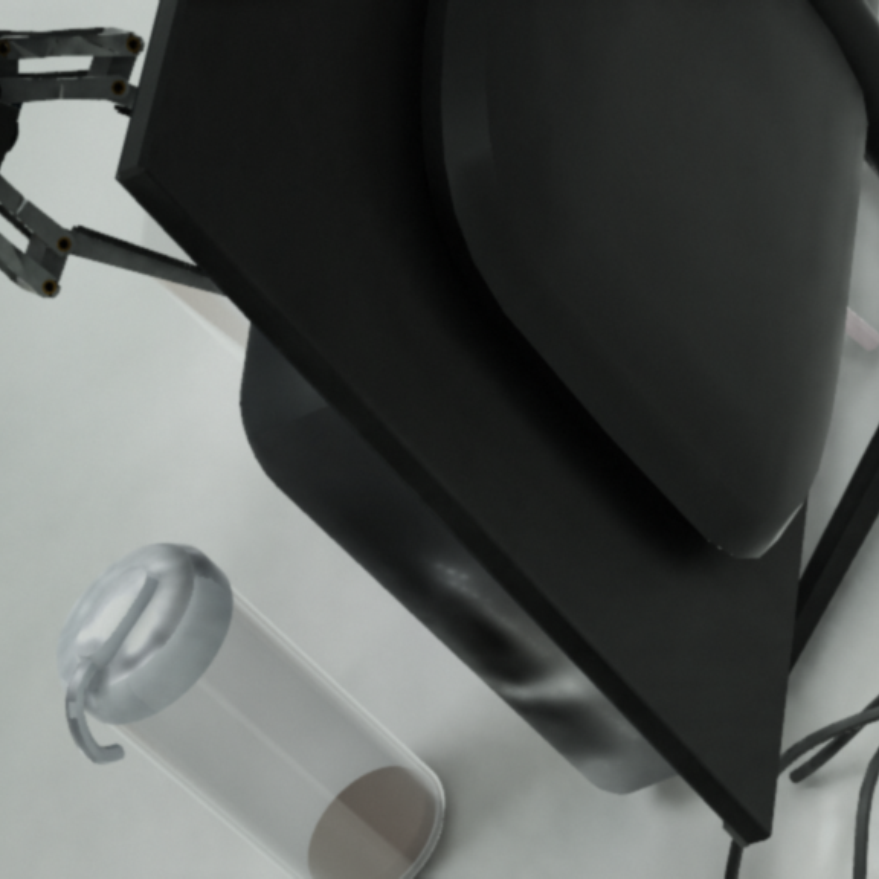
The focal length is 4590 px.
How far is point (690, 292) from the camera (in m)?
1.527
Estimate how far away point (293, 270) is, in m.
1.385
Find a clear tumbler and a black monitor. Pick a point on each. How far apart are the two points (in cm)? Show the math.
Clear tumbler: at (281, 711), depth ≈ 176.5 cm
Black monitor: at (418, 191), depth ≈ 146.3 cm
Offset across the image ≈ 19.4 cm
Depth offset = 176.5 - 146.3 = 30.2 cm
Straight-line distance = sqrt(offset across the image^2 + depth offset^2) = sqrt(19.4^2 + 30.2^2) = 35.9 cm
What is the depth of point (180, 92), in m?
1.359
